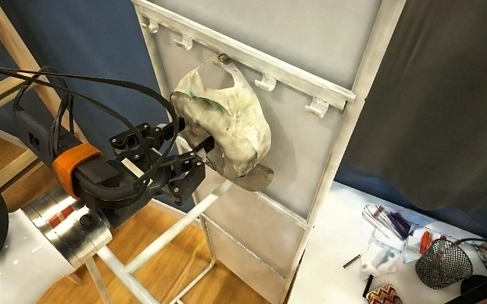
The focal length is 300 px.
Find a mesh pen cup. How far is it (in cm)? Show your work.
Location: (424, 270)
Edge pixels: (429, 287), (461, 247)
Size in pixels = sqrt((461 - 429)^2 + (287 - 247)^2) = 51 px
Physical size: about 12.9 cm
Depth = focal length * physical size / size in pixels = 300 * 12.9 / 51 = 75.9 cm
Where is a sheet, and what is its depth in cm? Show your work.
Location: (380, 236)
Edge pixels: (361, 240), (405, 242)
Size in pixels = sqrt((405 - 361)^2 + (242 - 240)^2) = 44 px
Physical size: about 12.9 cm
Depth = focal length * physical size / size in pixels = 300 * 12.9 / 44 = 88.0 cm
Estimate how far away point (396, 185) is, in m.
0.804
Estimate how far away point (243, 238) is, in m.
0.952
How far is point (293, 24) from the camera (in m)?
0.329
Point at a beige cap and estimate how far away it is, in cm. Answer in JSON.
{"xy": [227, 108], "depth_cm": 36.4}
